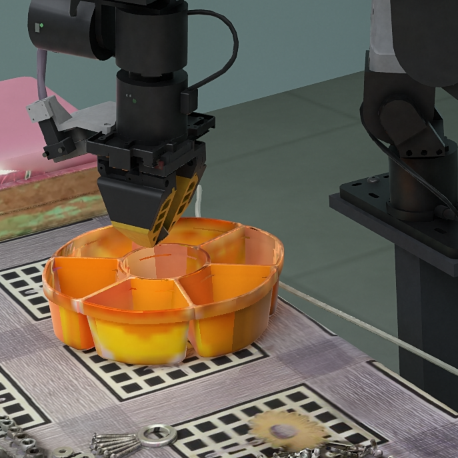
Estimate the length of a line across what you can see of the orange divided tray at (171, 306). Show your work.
Physical size ≈ 18.8 cm
Opposite edges: (49, 305), (279, 278)
Apparent size = √((279 − 49)² + (305 − 278)²) = 232 px
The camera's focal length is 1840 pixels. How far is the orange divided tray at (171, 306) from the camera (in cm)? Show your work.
Distance = focal length × physical size ÷ apparent size = 1840 × 18.8 ÷ 232 = 149.1 cm
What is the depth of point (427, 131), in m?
1.61
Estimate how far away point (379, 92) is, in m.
1.61
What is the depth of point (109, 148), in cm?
144.3
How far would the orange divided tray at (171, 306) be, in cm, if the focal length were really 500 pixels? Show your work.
Distance = focal length × physical size ÷ apparent size = 500 × 18.8 ÷ 232 = 40.5 cm
